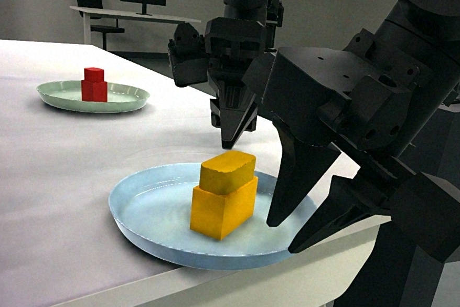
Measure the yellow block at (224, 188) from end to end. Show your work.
Physical size ≈ 8.0 cm
Endpoints: (217, 239), (230, 150)
Size in pixels = sqrt((230 - 217)^2 + (239 - 150)^2) = 90 px
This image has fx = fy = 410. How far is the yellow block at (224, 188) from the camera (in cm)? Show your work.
Depth = focal length * physical size / size in pixels = 410 * 8.0 / 90 = 36.4 cm
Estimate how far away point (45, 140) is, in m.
0.522
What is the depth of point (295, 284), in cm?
46.1
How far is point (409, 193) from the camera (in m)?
0.208
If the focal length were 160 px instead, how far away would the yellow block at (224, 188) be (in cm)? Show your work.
Depth = focal length * physical size / size in pixels = 160 * 8.0 / 90 = 14.2 cm
